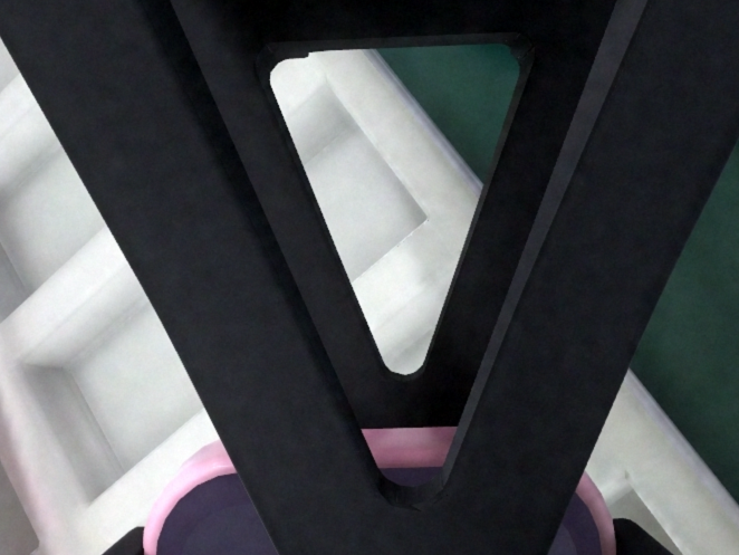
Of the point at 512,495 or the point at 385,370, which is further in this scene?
the point at 385,370

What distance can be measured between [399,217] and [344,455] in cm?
19.6

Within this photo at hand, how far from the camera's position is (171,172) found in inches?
2.72

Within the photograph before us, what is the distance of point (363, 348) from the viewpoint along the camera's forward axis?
128 mm

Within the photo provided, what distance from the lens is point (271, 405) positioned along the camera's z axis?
76mm

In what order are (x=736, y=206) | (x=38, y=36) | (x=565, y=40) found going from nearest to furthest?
1. (x=38, y=36)
2. (x=565, y=40)
3. (x=736, y=206)

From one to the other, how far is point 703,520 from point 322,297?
0.385 ft

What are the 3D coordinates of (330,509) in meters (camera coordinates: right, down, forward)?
(-0.003, 0.018, 0.078)

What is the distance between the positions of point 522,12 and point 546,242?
64mm

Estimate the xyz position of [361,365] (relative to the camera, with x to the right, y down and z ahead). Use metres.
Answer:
(-0.001, 0.011, 0.129)

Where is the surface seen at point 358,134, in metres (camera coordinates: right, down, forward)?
(-0.003, -0.040, 0.279)

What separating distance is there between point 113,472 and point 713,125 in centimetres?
24.7

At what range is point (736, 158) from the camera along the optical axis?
24.6 centimetres

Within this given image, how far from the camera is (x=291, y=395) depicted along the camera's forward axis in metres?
0.075

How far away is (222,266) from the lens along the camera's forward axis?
7.2cm

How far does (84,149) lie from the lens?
68 millimetres

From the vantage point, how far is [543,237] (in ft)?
0.239

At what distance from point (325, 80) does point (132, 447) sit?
12.0 centimetres

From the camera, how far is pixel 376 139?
0.248 meters

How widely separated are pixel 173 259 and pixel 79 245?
24.7 centimetres

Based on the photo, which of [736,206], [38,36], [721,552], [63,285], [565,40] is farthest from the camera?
[63,285]

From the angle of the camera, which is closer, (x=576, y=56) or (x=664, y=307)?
(x=576, y=56)
